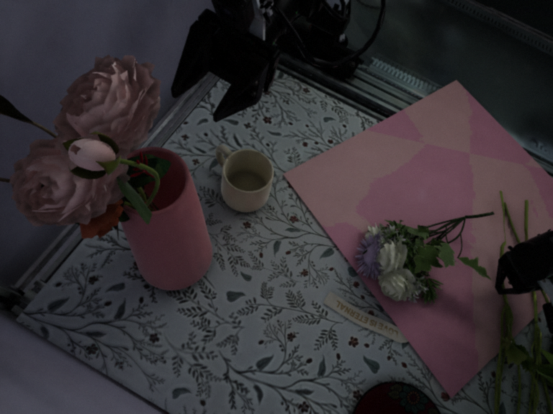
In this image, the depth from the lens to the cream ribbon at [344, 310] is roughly 670 mm.
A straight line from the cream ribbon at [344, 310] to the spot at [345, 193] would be 233 mm long.
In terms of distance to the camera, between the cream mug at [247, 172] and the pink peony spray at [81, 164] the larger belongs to the cream mug.
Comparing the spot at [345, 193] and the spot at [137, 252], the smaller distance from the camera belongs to the spot at [137, 252].
